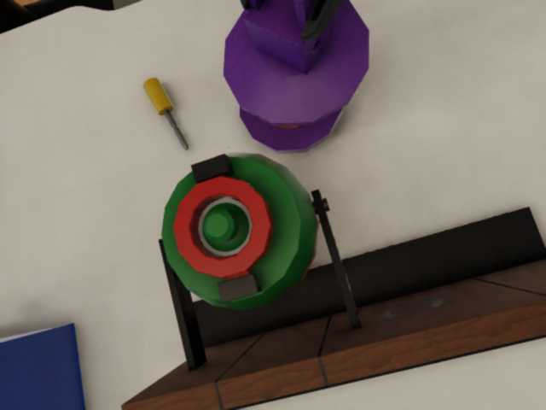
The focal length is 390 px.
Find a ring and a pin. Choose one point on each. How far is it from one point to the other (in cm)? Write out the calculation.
Ring: pixel (188, 244), depth: about 24.7 cm
Pin: pixel (155, 90), depth: about 40.4 cm
Difference in the image plane: about 15.9 cm
Depth difference = 40.4 - 24.7 = 15.7 cm
Total distance = sqrt(difference in the image plane^2 + depth difference^2) = sqrt(15.9^2 + 15.7^2) = 22.3 cm
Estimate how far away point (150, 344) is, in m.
0.396
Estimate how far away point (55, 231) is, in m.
0.431
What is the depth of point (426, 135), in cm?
36.6
